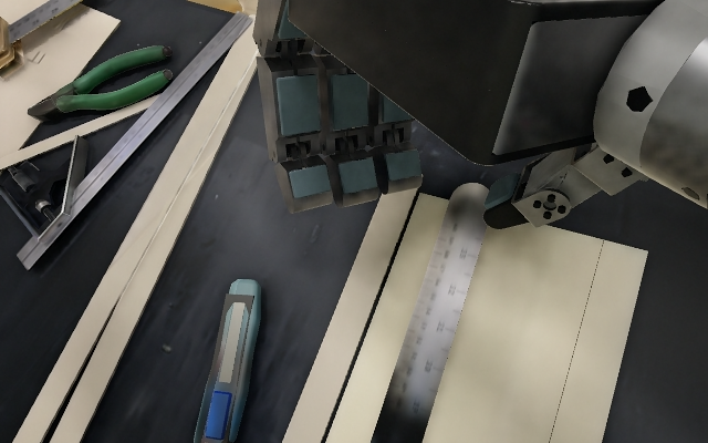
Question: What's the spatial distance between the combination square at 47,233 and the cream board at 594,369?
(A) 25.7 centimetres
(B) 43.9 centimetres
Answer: B

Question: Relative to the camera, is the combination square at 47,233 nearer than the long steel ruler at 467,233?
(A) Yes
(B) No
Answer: B

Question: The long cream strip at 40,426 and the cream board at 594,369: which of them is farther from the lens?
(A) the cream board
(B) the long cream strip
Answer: B

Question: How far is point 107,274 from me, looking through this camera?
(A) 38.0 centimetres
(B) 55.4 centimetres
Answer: A

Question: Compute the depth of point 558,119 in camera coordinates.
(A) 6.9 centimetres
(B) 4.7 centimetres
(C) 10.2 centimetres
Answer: C

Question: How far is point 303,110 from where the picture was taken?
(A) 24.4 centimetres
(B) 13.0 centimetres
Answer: A

